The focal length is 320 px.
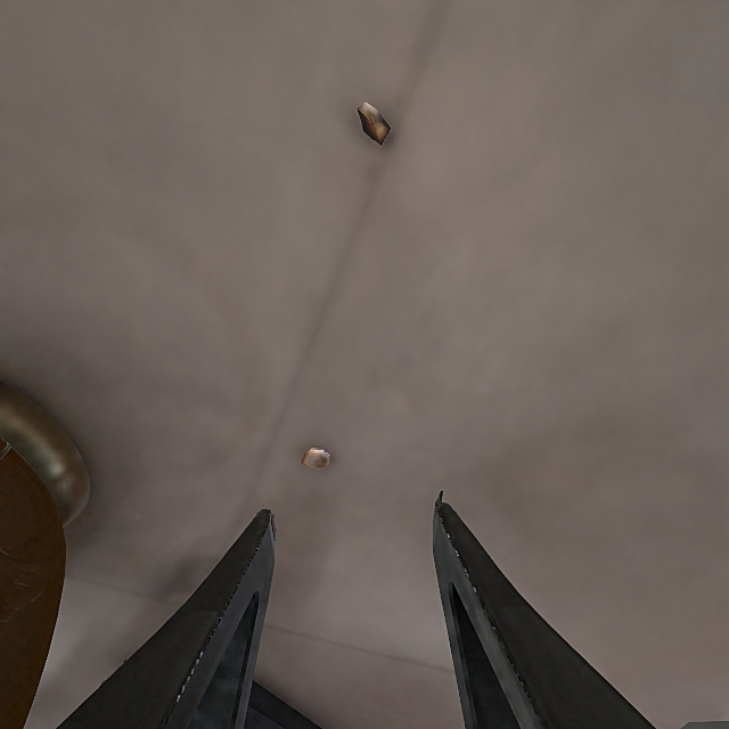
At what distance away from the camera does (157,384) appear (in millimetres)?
120

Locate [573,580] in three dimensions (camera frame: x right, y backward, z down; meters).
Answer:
(0.109, -0.167, 0.112)

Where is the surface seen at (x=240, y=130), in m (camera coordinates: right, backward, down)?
(-0.033, -0.084, -0.062)

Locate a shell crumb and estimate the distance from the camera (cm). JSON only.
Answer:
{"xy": [377, 133], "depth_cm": 8.2}

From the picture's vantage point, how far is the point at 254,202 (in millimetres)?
92

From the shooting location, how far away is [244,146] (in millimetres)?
86

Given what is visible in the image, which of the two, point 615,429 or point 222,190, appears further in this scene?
point 615,429

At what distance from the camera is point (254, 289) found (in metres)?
0.103

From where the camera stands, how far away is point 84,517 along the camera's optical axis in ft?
0.504

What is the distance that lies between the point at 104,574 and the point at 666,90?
0.976ft

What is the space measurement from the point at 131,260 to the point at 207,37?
6.2 cm

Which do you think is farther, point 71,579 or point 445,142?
point 71,579

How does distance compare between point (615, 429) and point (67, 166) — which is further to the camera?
point (615, 429)

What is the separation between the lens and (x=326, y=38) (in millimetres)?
76

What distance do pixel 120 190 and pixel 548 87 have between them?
0.117 metres

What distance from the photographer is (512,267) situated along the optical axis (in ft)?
0.322

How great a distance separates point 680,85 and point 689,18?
0.012m

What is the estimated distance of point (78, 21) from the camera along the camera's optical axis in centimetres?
7.6
